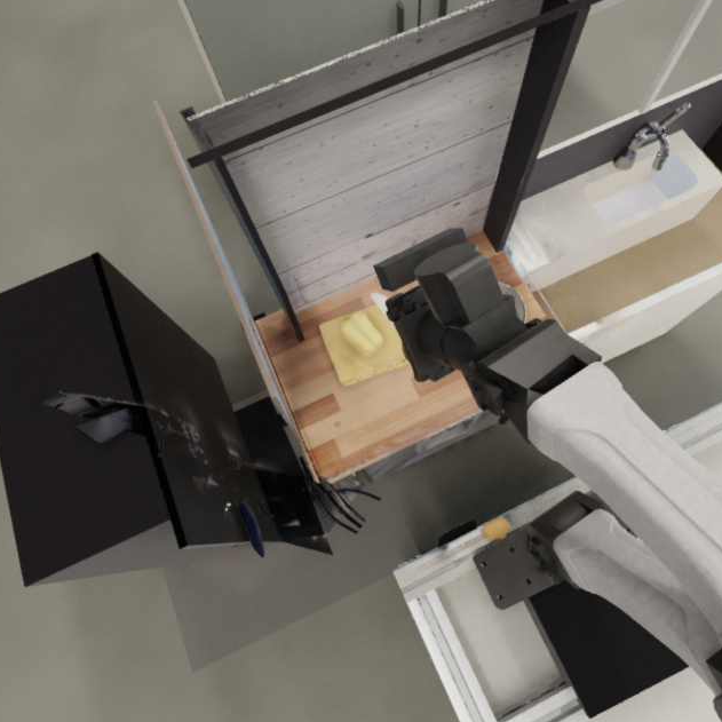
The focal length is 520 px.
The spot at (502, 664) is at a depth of sixty-six centimetres.
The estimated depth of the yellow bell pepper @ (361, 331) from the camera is seventy-two centimetres.
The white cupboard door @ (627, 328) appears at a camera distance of ninety-three centimetres.
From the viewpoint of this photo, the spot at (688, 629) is thirty-five centimetres away.
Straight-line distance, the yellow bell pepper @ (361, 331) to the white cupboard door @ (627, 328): fifty-three centimetres.
